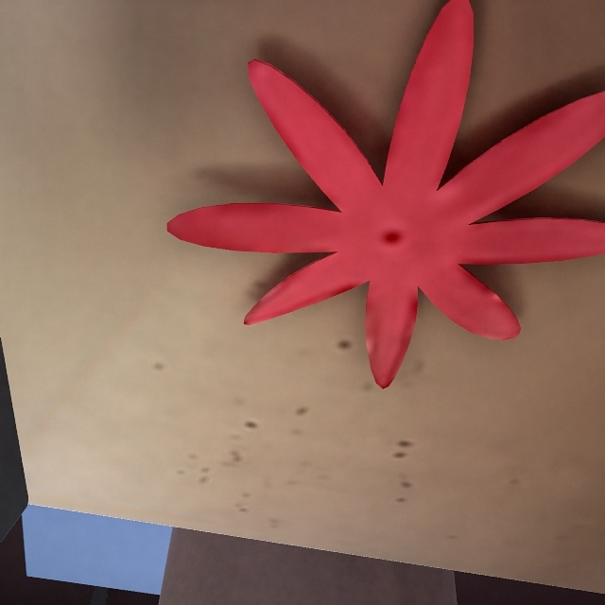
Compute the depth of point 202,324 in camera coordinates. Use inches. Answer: 5.3 in
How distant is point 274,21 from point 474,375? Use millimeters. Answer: 81 mm
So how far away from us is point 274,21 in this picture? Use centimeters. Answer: 9.0 cm
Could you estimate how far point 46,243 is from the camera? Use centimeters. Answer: 12.0 cm
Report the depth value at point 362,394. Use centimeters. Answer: 14.7 cm
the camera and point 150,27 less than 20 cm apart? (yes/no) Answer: yes
